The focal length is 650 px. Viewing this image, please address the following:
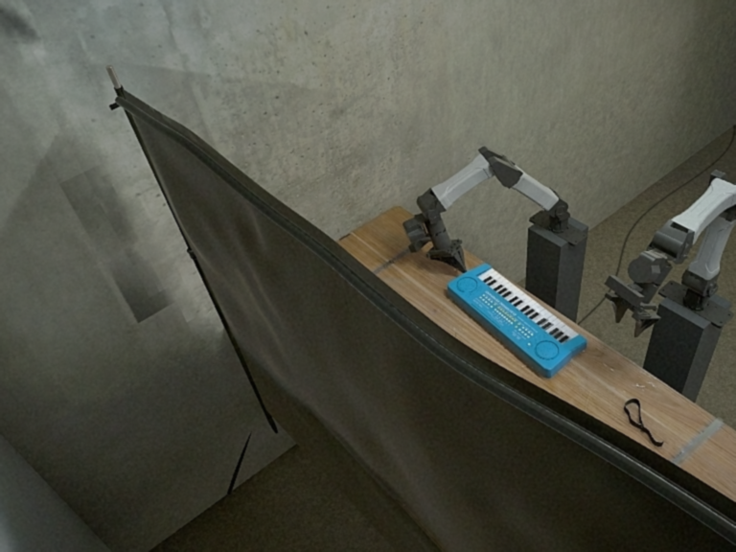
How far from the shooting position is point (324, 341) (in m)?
1.310

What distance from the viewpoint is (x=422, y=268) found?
84.72 inches

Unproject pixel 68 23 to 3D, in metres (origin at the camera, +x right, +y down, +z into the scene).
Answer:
(-0.667, -0.562, 1.455)

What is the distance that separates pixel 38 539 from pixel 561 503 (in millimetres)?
1292

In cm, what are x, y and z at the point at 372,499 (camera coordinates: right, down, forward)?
(1.3, 65.0, 189.8)

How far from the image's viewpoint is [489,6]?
87.26 inches

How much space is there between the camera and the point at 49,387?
188.2 centimetres

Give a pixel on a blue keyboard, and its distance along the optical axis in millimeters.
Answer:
(488,307), 1934 millimeters

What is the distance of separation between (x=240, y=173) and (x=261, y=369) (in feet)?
3.413

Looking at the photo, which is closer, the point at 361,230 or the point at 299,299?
the point at 299,299

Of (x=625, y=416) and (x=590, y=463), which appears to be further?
(x=625, y=416)

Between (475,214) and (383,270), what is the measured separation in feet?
2.434

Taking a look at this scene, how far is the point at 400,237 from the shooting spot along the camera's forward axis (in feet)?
7.478

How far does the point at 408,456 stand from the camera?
4.270ft

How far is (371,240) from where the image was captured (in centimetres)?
228.9

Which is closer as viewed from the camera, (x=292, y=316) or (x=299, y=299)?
(x=299, y=299)

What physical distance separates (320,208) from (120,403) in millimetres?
897

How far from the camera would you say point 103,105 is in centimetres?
159.0
